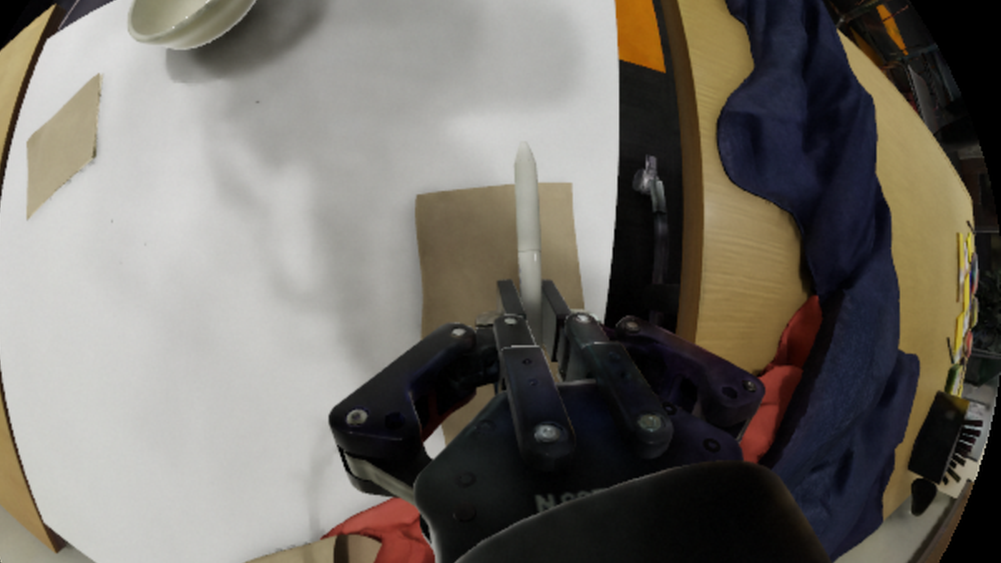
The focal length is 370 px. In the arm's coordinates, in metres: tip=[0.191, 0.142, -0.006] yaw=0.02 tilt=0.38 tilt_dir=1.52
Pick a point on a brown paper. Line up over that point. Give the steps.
Brown paper: at (82, 148)
Where the gripper would land: (504, 292)
Offset right in the image ~ -0.403 m
Offset up in the image ~ 0.159 m
Image right, in the arm's axes = (cos(yaw), sin(yaw)) = (cos(0.02), sin(0.02)) = (1.000, 0.020)
Image up, in the arm's axes = (-sin(yaw), cos(yaw)) = (-0.020, 1.000)
Move = offset right * image right + offset up * image up = -0.403 * (1.000, 0.020) + 0.159 * (-0.020, 1.000) = (-0.406, 0.151) m
Goal = tip + move = (0.191, 0.142) + (-0.406, 0.151) = (-0.215, 0.293) m
Length of the move = sqrt((-0.406)**2 + 0.151**2) = 0.433 m
Lined up before the move (within 0.02 m)? 0.433 >= 0.02, so no
